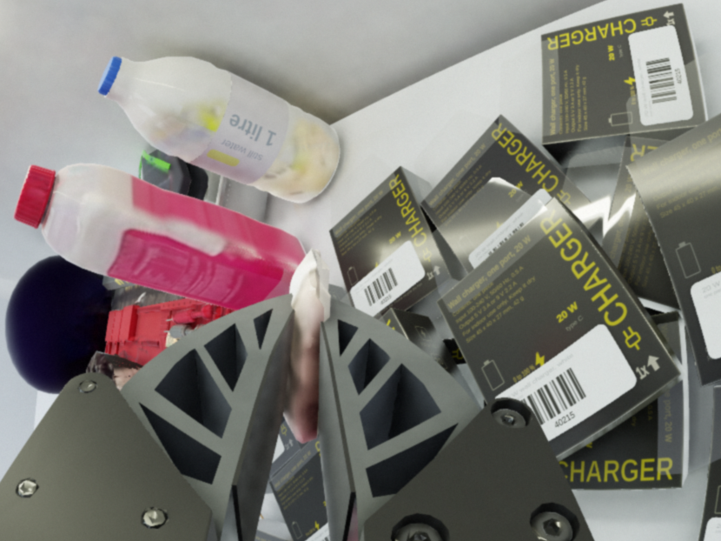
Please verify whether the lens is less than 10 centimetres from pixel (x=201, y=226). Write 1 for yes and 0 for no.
0
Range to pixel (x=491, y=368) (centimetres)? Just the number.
19.0
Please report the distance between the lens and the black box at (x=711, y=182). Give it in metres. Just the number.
0.137
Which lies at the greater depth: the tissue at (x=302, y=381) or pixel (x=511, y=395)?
pixel (x=511, y=395)
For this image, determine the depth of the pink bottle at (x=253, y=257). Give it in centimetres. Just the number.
33.8
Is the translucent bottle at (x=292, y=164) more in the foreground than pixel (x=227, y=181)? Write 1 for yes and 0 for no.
1
